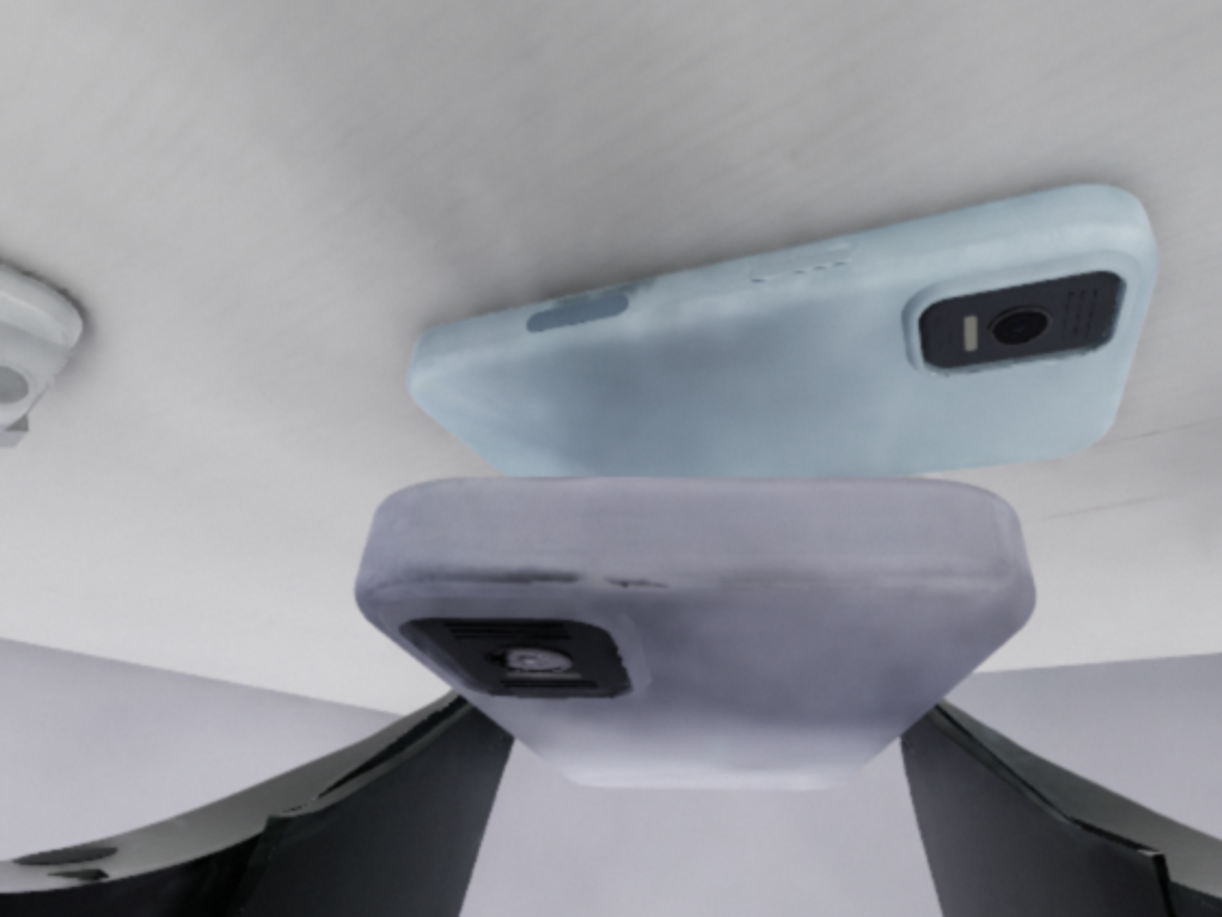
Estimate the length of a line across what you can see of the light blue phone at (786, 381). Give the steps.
True span ≈ 14.8 cm
Endpoints: (474, 451), (1150, 301)
Span in the image = √((1150 − 474)² + (451 − 301)²) = 692 px
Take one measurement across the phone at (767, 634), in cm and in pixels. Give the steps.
True span ≈ 6.9 cm
Endpoints: (383, 634), (1015, 634)
Span in the image = 1015 − 383 = 632 px
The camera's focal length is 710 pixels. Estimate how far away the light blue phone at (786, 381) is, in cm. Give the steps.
Depth = focal length × true span / span in the image = 710 × 14.8 / 692 = 15.2 cm
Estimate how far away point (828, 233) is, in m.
0.129
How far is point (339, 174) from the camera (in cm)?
12.3
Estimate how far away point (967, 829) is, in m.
0.106
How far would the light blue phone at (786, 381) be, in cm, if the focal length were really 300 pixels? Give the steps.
Depth = focal length × true span / span in the image = 300 × 14.8 / 692 = 6.4 cm
